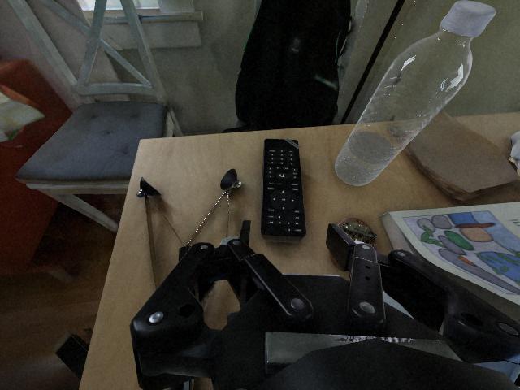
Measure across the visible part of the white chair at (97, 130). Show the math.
True span ≈ 79.7 cm
Edges: (93, 12), (101, 225)
Apparent span = sqrt((101 - 93)^2 + (225 - 12)^2) = 213 px
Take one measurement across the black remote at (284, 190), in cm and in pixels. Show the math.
True span ≈ 5.6 cm
Edges: (261, 190), (303, 190)
Apparent span = 303 - 261 = 42 px
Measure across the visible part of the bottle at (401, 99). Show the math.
True span ≈ 6.2 cm
Edges: (381, 80), (427, 123)
Apparent span = sqrt((427 - 381)^2 + (123 - 80)^2) = 63 px
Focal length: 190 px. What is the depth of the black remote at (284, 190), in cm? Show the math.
Distance from the camera = focal length * true span / apparent span = 190 * 5.6 / 42 = 25.3 cm
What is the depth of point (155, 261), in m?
0.226
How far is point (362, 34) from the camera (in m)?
0.863
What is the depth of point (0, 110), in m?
0.565
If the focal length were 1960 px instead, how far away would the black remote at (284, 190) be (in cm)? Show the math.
Distance from the camera = focal length * true span / apparent span = 1960 * 5.6 / 42 = 261.3 cm
